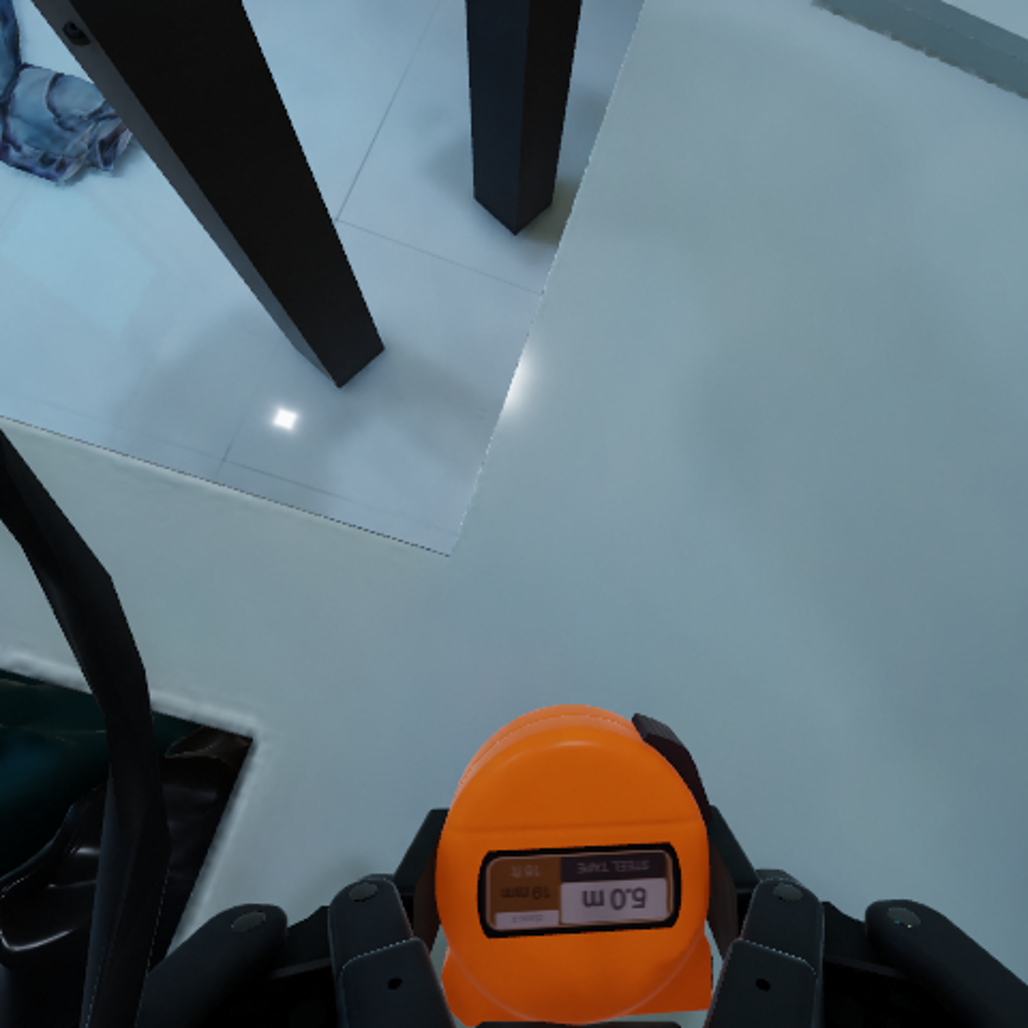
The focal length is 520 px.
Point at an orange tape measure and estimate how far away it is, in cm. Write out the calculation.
Pixel: (613, 795)
Opposite edges: (437, 868), (708, 859)
Apparent size = sqrt((708 - 437)^2 + (868 - 859)^2) = 271 px
Actual size ≈ 6.3 cm
Distance = focal length * actual size / apparent size = 520 * 6.3 / 271 = 12.1 cm
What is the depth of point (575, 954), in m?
0.118
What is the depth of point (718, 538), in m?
0.280
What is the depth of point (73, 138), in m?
1.083
